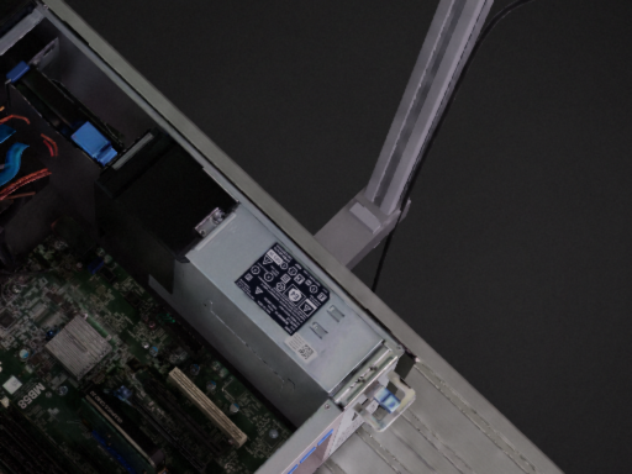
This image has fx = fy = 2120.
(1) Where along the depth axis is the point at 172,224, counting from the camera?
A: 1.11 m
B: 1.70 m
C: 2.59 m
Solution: B
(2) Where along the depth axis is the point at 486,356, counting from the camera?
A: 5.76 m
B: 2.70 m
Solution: B
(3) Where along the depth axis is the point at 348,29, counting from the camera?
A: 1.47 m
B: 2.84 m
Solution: B
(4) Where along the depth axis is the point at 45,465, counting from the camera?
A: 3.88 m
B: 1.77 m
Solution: B
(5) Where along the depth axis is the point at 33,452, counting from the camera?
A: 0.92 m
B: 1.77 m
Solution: B
